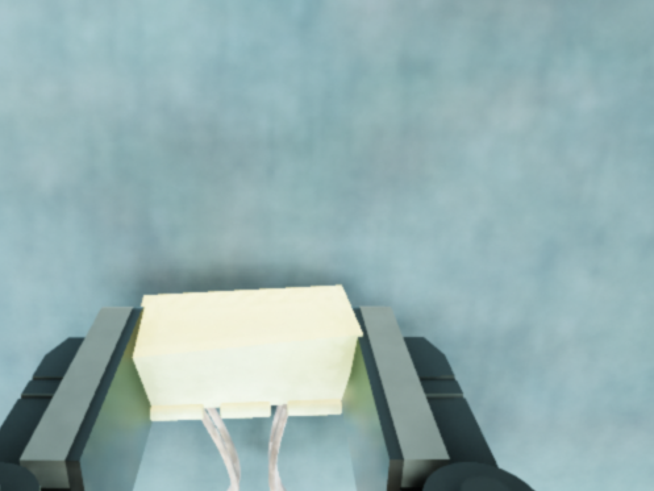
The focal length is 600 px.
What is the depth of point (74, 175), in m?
0.11
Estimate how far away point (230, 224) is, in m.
0.11
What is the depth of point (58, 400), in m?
0.07
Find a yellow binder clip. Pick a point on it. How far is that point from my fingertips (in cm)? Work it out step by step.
Where the fingertips would meet: at (247, 375), depth: about 9.8 cm
Yellow binder clip: at (212, 367), depth: about 9.4 cm
Ahead = object depth - fingertip depth = 9.4 - 9.8 = -0.4 cm
Right of the fingertips: about -0.5 cm
Down from the fingertips: about -0.2 cm
Straight-line distance = sqrt(ahead^2 + right^2 + down^2) = sqrt((-0.4)^2 + (-0.5)^2 + (-0.2)^2) = 0.7 cm
